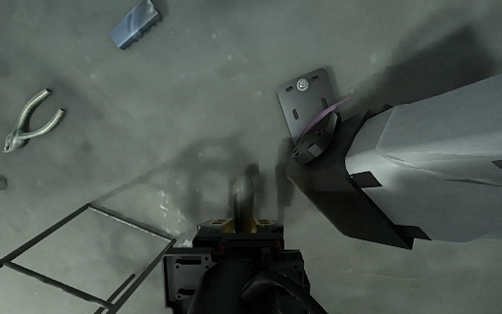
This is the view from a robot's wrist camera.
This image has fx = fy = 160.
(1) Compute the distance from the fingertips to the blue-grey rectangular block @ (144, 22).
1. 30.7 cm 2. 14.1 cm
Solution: 1
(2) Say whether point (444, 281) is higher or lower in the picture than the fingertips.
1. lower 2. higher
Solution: 1
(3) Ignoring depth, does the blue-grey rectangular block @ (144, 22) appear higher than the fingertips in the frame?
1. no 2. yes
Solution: 2
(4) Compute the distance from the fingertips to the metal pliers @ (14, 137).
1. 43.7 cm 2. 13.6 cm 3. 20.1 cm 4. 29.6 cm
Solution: 1
